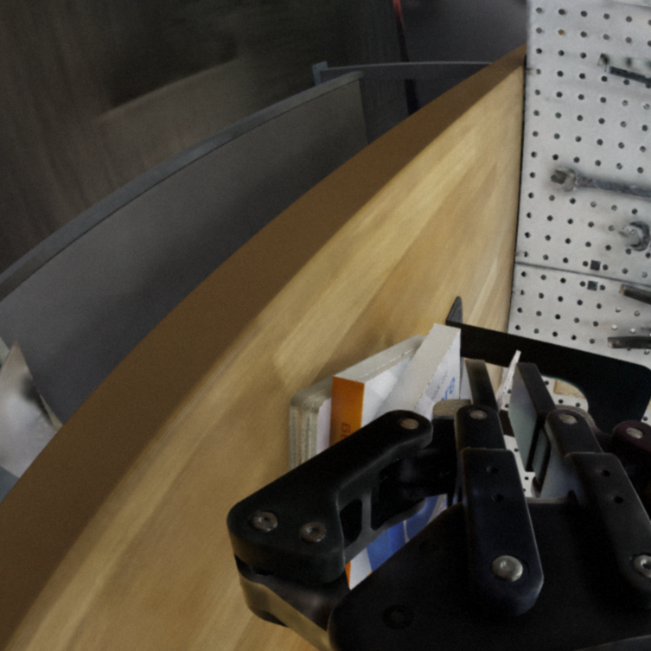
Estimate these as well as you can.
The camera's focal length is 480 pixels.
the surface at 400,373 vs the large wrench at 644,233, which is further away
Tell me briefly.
Probably the large wrench at 644,233.
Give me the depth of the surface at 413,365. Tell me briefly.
Around 19.6cm.
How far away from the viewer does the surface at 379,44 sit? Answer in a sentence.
Its depth is about 165.7cm.
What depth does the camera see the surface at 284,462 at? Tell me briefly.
Looks like 17.4cm.
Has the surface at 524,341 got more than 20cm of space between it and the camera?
Yes
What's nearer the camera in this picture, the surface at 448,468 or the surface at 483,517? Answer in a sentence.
The surface at 483,517 is closest.
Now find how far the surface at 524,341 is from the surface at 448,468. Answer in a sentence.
That's roughly 21.1cm.
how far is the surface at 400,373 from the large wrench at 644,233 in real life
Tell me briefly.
Roughly 42.2cm in a straight line.
